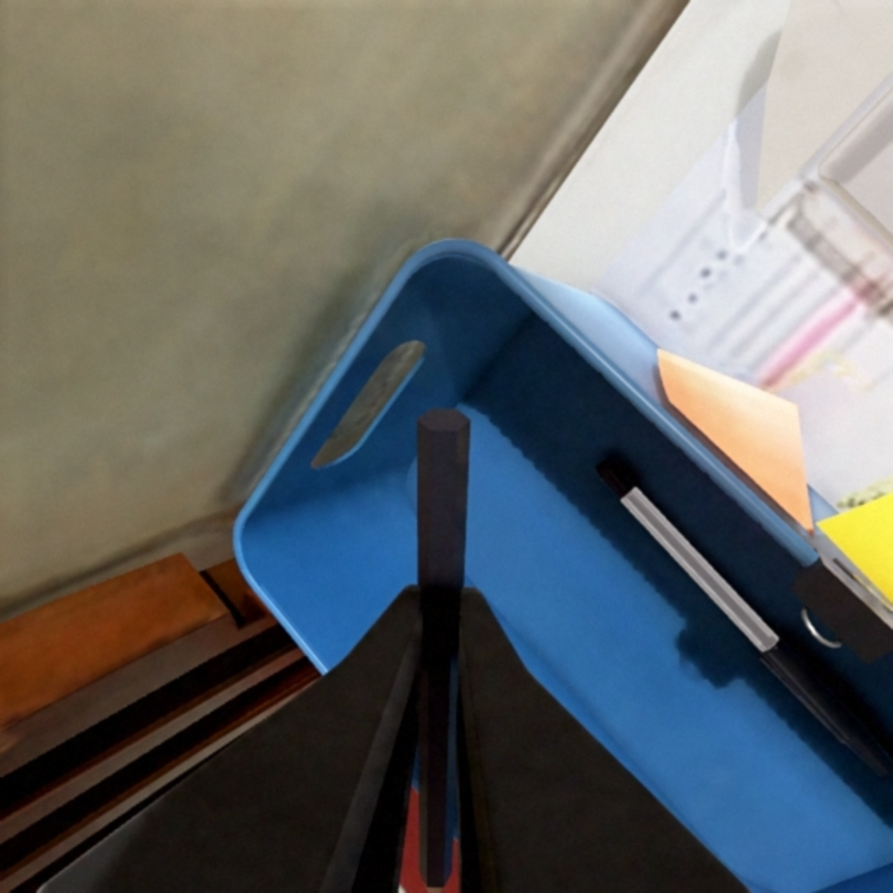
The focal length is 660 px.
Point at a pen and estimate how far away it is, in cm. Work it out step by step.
Pixel: (645, 516)
Endpoints: (600, 462), (772, 647)
Size in pixels = √((772 − 600)² + (647 − 462)²) = 253 px
True size ≈ 9.3 cm
Depth = focal length × true size ÷ size in pixels = 660 × 9.3 ÷ 253 = 24.3 cm
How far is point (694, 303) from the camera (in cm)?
24.7
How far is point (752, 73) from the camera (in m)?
0.221
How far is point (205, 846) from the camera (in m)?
0.049
